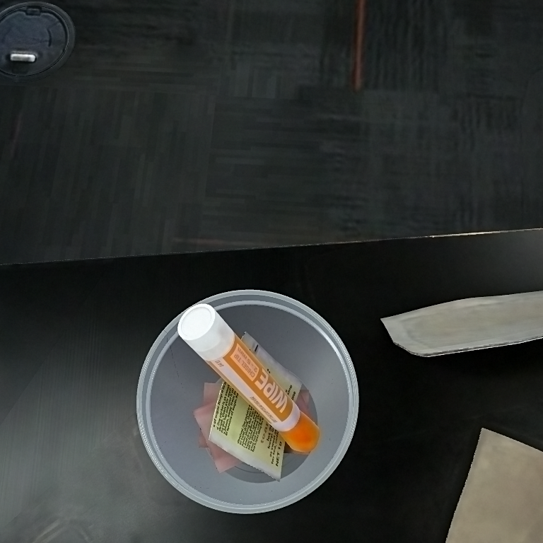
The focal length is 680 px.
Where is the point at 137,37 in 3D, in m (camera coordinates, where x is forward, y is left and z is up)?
(1.665, 0.326, 0.569)

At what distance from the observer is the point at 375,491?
37.6 centimetres

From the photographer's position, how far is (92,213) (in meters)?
1.518

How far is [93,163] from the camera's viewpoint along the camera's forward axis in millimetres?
1558

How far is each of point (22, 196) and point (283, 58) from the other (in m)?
0.686

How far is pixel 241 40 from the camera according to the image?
1.654 meters

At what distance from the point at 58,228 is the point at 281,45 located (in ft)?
2.238

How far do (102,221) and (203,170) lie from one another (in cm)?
25.2

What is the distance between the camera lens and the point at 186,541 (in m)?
0.371

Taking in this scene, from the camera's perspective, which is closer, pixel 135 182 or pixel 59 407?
pixel 59 407

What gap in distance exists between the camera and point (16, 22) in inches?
66.32

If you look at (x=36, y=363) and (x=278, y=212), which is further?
(x=278, y=212)

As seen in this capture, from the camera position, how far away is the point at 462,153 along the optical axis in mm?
1542

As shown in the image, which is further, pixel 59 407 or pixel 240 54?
pixel 240 54

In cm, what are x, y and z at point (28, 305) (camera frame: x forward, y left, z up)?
(41.5, 14.7, -2.0)

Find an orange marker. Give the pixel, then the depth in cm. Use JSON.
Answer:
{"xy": [219, 354], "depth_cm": 29.0}

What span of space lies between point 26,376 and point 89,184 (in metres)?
1.199

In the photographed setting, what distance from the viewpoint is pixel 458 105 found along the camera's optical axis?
158.1 centimetres
